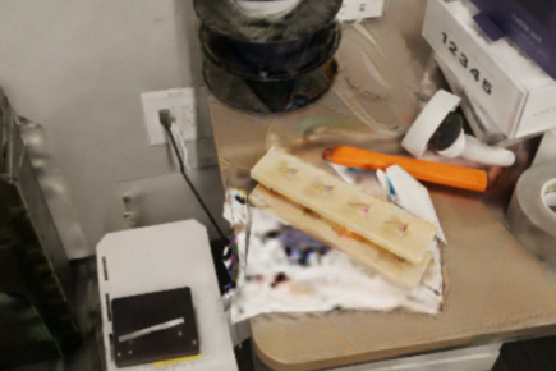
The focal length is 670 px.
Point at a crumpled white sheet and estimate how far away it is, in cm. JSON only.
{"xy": [298, 273], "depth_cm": 75.6}
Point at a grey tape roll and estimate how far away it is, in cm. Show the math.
Position in the image: (531, 233)
Edges: (550, 161), (550, 264)
Span in pixels = 264 − 161 = 103 px
True span ≈ 12.1 cm
Depth = focal length × true span / span in pixels = 670 × 12.1 / 103 = 78.7 cm
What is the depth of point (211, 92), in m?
0.98
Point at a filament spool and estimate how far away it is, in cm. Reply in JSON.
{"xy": [267, 27], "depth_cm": 85.8}
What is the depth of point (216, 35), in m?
0.96
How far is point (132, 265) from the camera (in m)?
1.19
